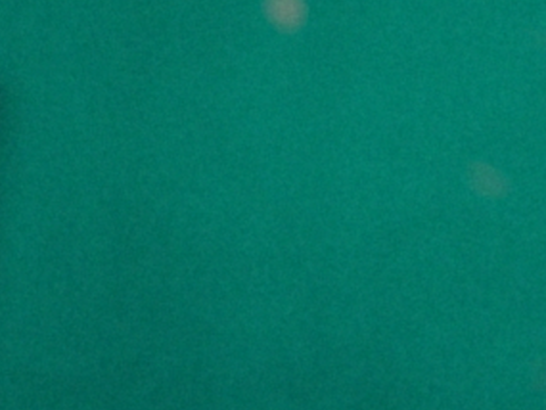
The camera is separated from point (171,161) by 16 centimeters.
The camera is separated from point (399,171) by 16 centimeters.
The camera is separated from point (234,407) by 17 centimeters.
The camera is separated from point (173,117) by 16 centimeters.
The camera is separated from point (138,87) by 16 centimeters.
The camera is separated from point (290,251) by 16 centimeters.
